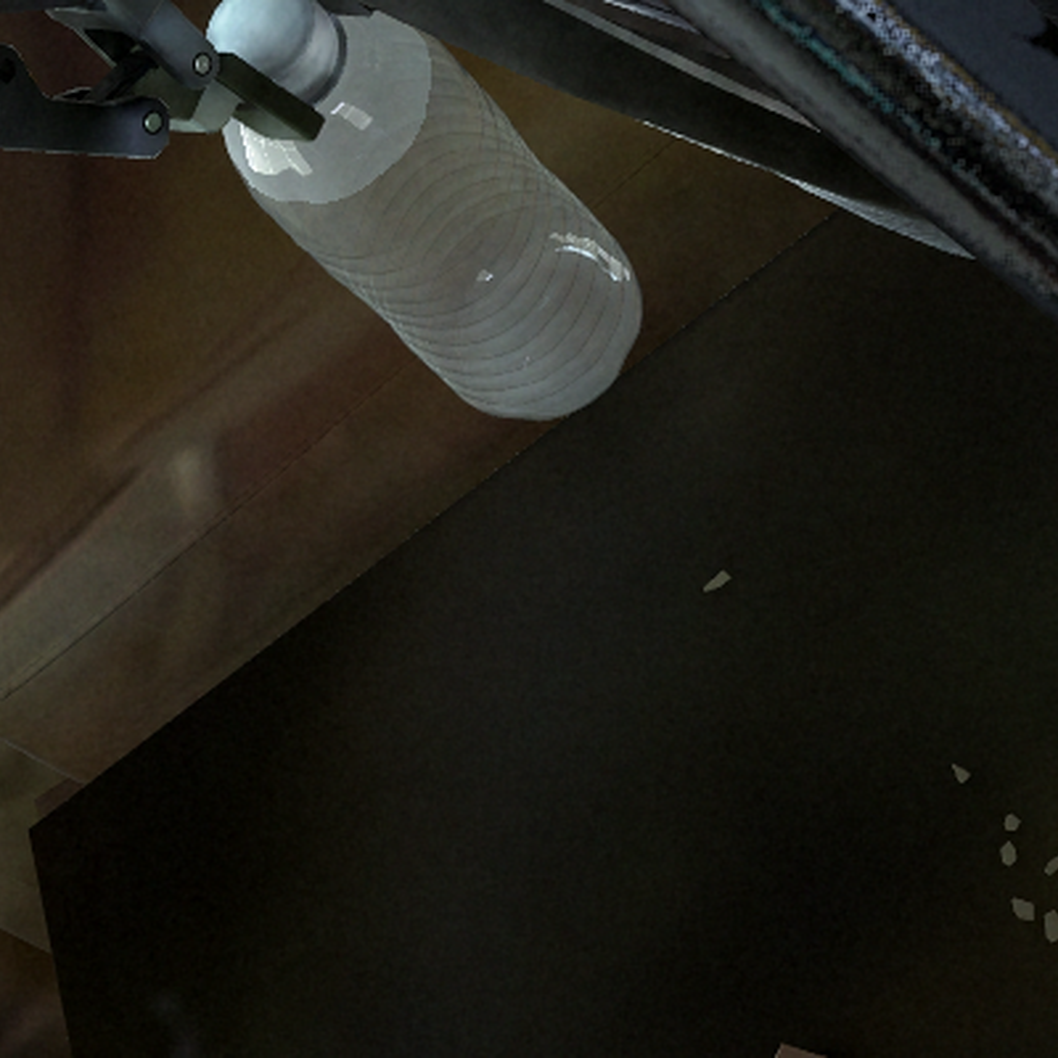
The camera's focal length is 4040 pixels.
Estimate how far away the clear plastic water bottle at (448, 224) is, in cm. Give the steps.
True span ≈ 5.9 cm
Edge pixels: (365, 303), (530, 148)
Span in pixels = √((530 - 365)² + (303 - 148)²) = 226 px
Depth = focal length · true span / span in pixels = 4040 · 5.9 / 226 = 105.5 cm
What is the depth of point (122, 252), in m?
1.881
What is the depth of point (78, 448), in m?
1.847
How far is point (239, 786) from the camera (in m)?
1.654
